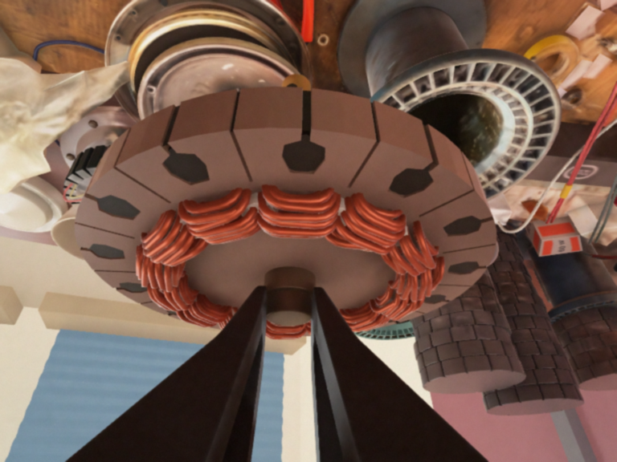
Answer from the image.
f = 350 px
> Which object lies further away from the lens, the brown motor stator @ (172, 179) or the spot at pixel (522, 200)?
the spot at pixel (522, 200)
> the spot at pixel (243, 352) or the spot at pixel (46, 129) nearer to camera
the spot at pixel (243, 352)
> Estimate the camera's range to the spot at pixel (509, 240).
approximately 61.2 cm
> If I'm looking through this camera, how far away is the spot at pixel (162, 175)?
approximately 7.9 cm
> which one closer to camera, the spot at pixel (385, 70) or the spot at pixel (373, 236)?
the spot at pixel (373, 236)
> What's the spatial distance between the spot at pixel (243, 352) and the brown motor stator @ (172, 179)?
approximately 4.1 cm
